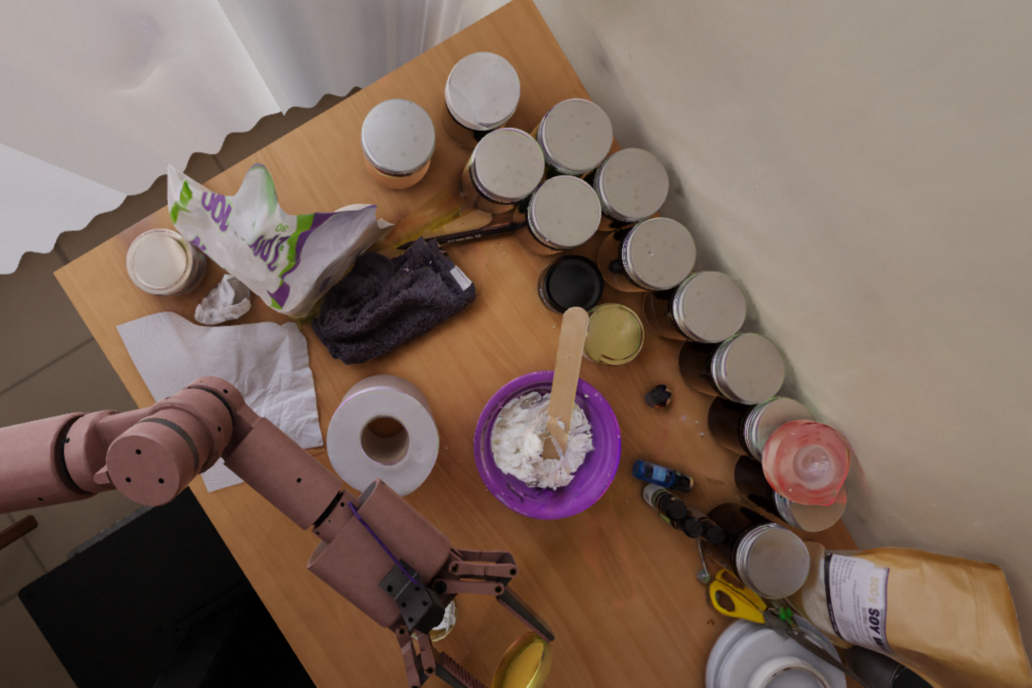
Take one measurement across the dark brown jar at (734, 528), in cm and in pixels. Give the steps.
Actual span ≈ 7.2 cm
Edge pixels: (715, 561), (748, 507)
Span in pixels = √((748 − 715)² + (561 − 507)²) = 63 px
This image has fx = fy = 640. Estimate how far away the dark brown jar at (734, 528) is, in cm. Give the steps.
Distance = focal length × actual span ÷ span in pixels = 640 × 7.2 ÷ 63 = 73.1 cm
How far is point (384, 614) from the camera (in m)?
0.503
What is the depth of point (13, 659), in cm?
142.2
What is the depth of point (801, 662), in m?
0.709
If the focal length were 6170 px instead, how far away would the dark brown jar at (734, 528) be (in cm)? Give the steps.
Distance = focal length × actual span ÷ span in pixels = 6170 × 7.2 ÷ 63 = 705.1 cm
